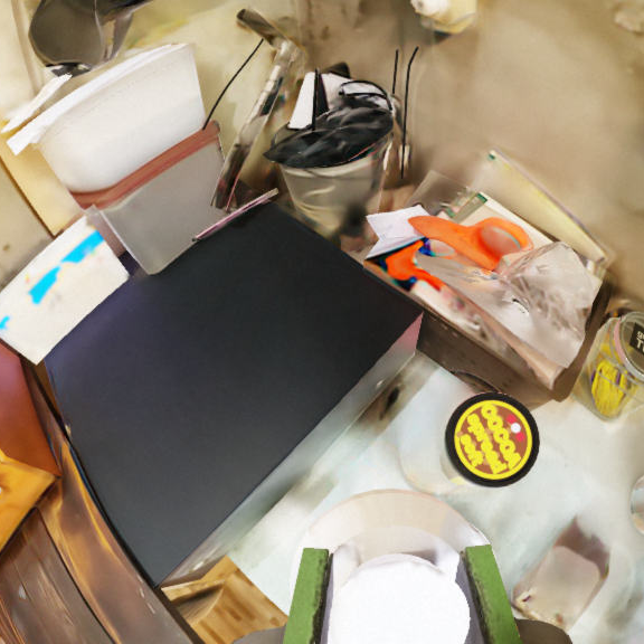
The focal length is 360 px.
(1) How far to the left or right of where the gripper is pointing is the black box at (193, 396)?
Solution: Left by 195 mm
(2) Would the gripper still be short of the black box at (193, 396) after advancing 500 mm in the direction it points? True or false?
Solution: False
